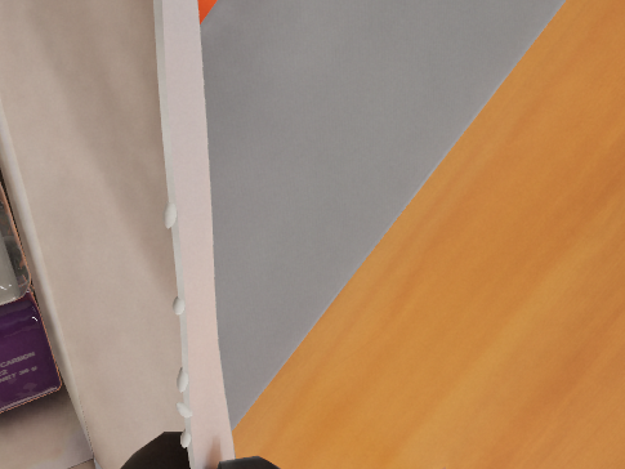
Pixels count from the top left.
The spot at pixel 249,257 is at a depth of 7.2 inches.
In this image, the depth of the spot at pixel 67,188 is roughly 3.3 inches.
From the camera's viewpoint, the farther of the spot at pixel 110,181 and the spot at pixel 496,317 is the spot at pixel 496,317.
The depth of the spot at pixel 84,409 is 5.0 inches.
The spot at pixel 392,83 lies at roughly 7.0 inches from the camera.
